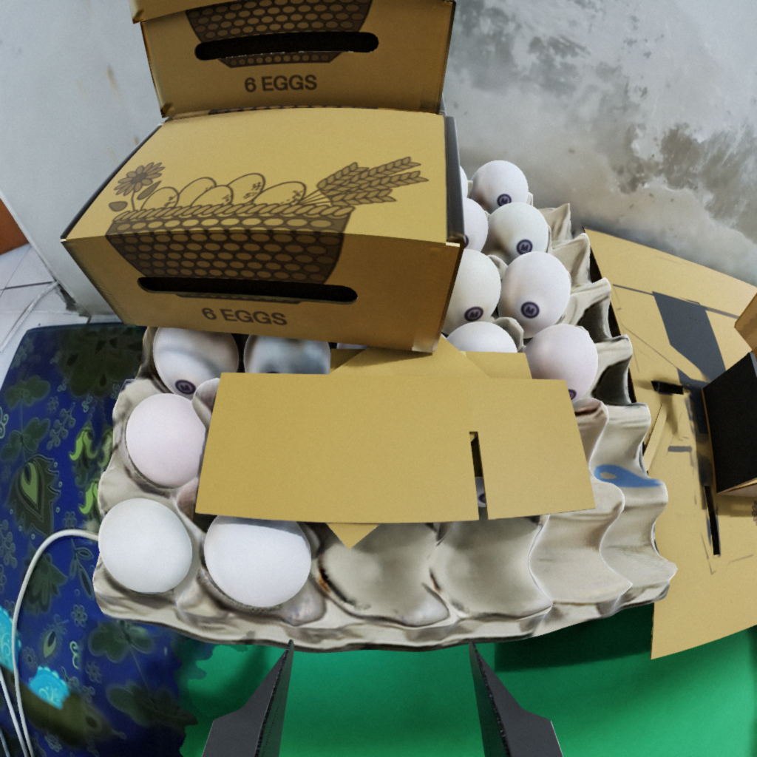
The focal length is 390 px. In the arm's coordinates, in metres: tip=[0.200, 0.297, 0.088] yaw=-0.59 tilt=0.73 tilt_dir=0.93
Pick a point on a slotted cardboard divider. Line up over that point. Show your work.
Slotted cardboard divider: at (407, 455)
Going straight down, the gripper lands at: (374, 625)
Offset right in the picture ≈ 0.010 m
Offset up in the picture ≈ 0.064 m
Picture right, in the arm's axes = (cos(yaw), sin(yaw)) = (cos(-0.59), sin(-0.59)) = (0.831, -0.556)
Picture up, in the arm's axes = (-sin(yaw), cos(yaw)) = (0.556, 0.831)
Move = offset right × picture right + offset up × picture up = 0.010 × (0.831, -0.556) + 0.064 × (0.556, 0.831) = (0.044, 0.048) m
Target = tip + move = (0.200, 0.297) + (0.044, 0.048) = (0.244, 0.345) m
Distance to move = √(0.044² + 0.048²) = 0.065 m
Lined up already (within 0.02 m)? 0.065 ≥ 0.02, so no
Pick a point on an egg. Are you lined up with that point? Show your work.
Egg: at (261, 574)
Going straight down, the gripper lands at: (374, 625)
Offset right in the picture ≈ -0.041 m
Offset up in the picture ≈ 0.021 m
Picture right, in the arm's axes = (cos(yaw), sin(yaw)) = (cos(-0.59), sin(-0.59)) = (0.831, -0.556)
Picture up, in the arm's axes = (-sin(yaw), cos(yaw)) = (0.556, 0.831)
Move = offset right × picture right + offset up × picture up = -0.041 × (0.831, -0.556) + 0.021 × (0.556, 0.831) = (-0.022, 0.040) m
Target = tip + move = (0.200, 0.297) + (-0.022, 0.040) = (0.178, 0.337) m
Distance to move = √((-0.022)² + 0.040²) = 0.046 m
Lined up (within 0.02 m)? 0.046 ≥ 0.02, so no
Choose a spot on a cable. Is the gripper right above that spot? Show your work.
Cable: at (59, 535)
Going straight down, the gripper lands at: (374, 625)
Offset right in the picture ≈ -0.344 m
Offset up in the picture ≈ 0.016 m
Picture right, in the arm's axes = (cos(yaw), sin(yaw)) = (cos(-0.59), sin(-0.59)) = (0.831, -0.556)
Picture up, in the arm's axes = (-sin(yaw), cos(yaw)) = (0.556, 0.831)
Move = offset right × picture right + offset up × picture up = -0.344 × (0.831, -0.556) + 0.016 × (0.556, 0.831) = (-0.277, 0.205) m
Target = tip + move = (0.200, 0.297) + (-0.277, 0.205) = (-0.077, 0.502) m
Distance to move = √((-0.277)² + 0.205²) = 0.345 m
Lined up (within 0.02 m)? 0.345 ≥ 0.02, so no
